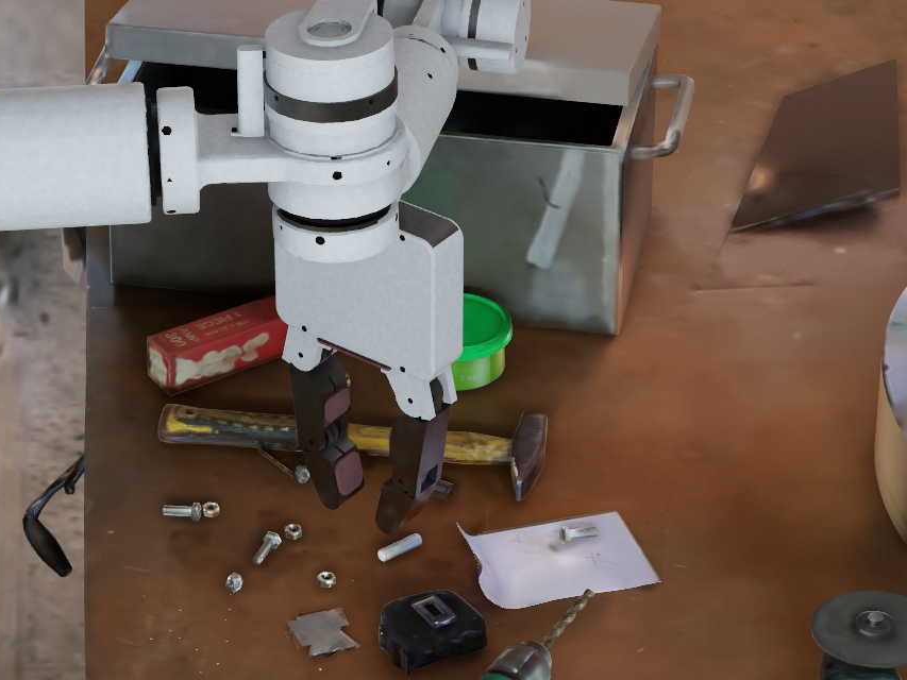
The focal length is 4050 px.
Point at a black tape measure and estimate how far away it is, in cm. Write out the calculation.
Pixel: (407, 621)
Edges: (379, 645), (476, 610)
Apparent size = sqrt((476 - 379)**2 + (645 - 610)**2) = 103 px
Actual size ~ 8.0 cm
Distance from the camera = focal length * actual size / apparent size = 4050 * 8.0 / 103 = 314.6 cm
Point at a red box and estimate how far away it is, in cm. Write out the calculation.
Pixel: (215, 342)
Edges: (206, 316), (227, 376)
Apparent size = sqrt((227 - 206)**2 + (376 - 316)**2) = 64 px
Actual size ~ 5.4 cm
Distance from the camera = focal length * actual size / apparent size = 4050 * 5.4 / 64 = 341.7 cm
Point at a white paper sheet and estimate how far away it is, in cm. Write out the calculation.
Pixel: (610, 564)
Edges: (477, 565), (644, 553)
Apparent size = sqrt((644 - 477)**2 + (565 - 553)**2) = 167 px
Actual size ~ 13.9 cm
Distance from the camera = focal length * actual size / apparent size = 4050 * 13.9 / 167 = 337.1 cm
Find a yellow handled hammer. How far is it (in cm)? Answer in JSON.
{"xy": [275, 428], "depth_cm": 336.5}
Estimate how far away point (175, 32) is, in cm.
346.5
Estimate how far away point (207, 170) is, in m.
2.65
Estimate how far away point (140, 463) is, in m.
3.36
